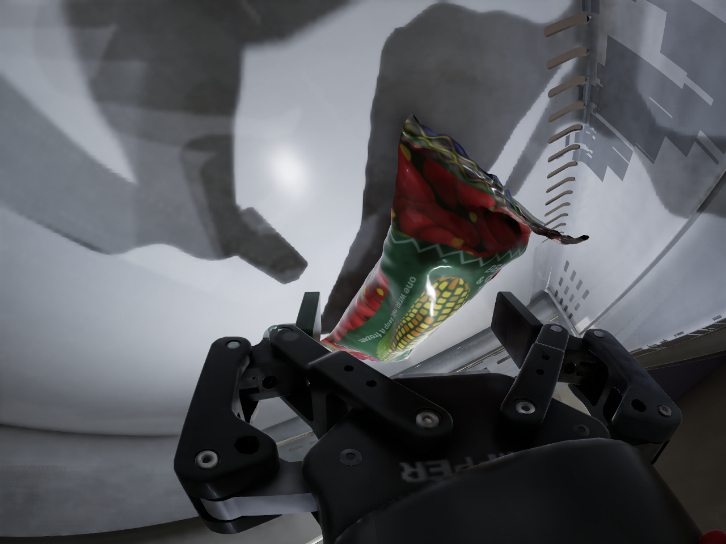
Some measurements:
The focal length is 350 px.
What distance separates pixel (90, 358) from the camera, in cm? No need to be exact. 15cm
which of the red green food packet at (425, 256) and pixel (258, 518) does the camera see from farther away The red green food packet at (425, 256)
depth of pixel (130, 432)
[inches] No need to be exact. 13in
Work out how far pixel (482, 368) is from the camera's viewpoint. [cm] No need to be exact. 43cm
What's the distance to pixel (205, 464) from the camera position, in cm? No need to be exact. 6cm
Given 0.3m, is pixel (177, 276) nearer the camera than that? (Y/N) Y
